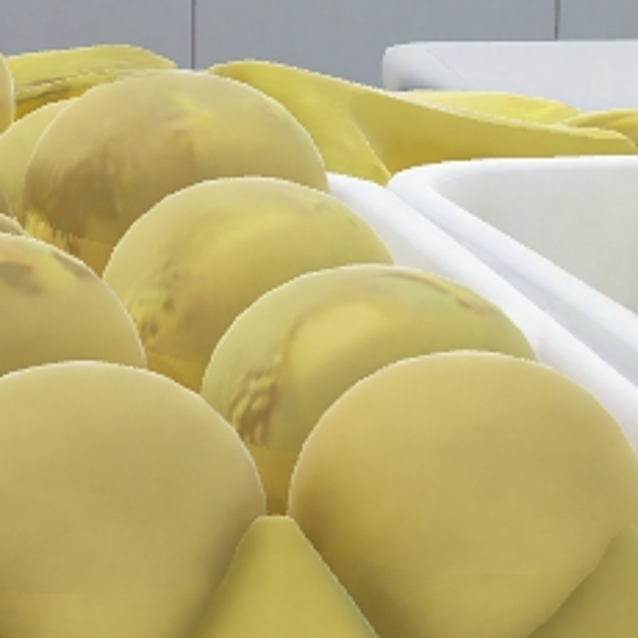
camera-to-spot at (101, 509) distance (inches) = 21.7
which nearer the spot at (267, 262) vs the spot at (220, 436) = spot at (220, 436)
the spot at (342, 628) depth from viewpoint (inches) = 22.0
measured distance the spot at (220, 436) to the spot at (342, 628) (inches) = 1.4
the spot at (214, 264) distance from viewpoint (inches) = 27.0
range to the spot at (214, 509) (inches) = 22.1
measured depth of the spot at (56, 503) (inches) = 21.7
